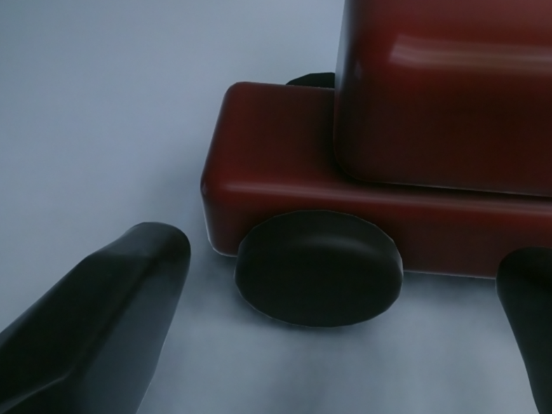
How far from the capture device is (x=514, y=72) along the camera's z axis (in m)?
0.079

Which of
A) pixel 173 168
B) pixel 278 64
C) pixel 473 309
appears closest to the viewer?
pixel 473 309

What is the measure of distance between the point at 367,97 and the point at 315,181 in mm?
29

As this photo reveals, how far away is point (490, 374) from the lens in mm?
127

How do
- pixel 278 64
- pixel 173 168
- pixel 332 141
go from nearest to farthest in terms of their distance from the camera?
1. pixel 332 141
2. pixel 173 168
3. pixel 278 64

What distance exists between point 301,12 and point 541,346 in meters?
0.236

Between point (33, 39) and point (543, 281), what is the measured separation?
0.850ft

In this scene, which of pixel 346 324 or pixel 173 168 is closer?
pixel 346 324

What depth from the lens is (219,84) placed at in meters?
0.219

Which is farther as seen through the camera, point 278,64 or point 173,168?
point 278,64

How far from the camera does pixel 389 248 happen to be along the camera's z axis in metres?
0.109

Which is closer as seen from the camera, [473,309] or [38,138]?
[473,309]

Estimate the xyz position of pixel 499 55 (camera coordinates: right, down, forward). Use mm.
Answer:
(40, -27, 79)

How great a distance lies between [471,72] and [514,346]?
0.310 ft

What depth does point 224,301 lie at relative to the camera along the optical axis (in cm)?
14.3

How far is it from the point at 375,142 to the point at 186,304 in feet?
0.272

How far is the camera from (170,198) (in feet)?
0.561

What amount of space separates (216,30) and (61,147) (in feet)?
0.365

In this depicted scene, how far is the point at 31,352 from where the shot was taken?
2.16 inches

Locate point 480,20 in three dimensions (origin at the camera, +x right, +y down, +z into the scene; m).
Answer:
(0.038, -0.035, 0.083)

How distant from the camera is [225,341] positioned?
0.134 meters

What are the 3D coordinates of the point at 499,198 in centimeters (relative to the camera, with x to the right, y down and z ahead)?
(5.5, -0.2, 10.7)

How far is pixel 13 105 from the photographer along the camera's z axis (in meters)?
0.205
